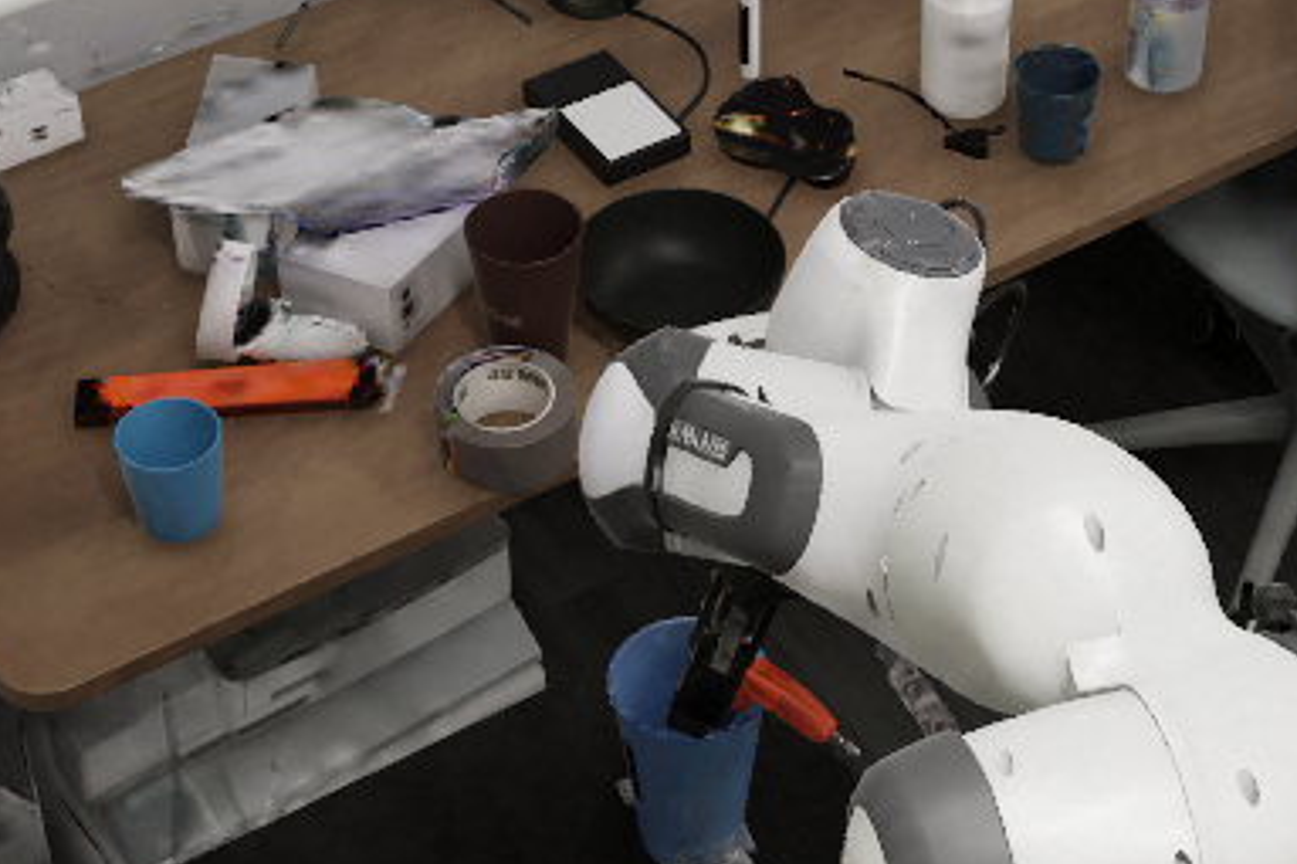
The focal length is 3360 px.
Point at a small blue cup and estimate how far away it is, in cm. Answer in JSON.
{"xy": [184, 476], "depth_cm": 239.8}
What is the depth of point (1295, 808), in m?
1.114
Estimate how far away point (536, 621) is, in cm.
337.8
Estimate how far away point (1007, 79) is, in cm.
289.4
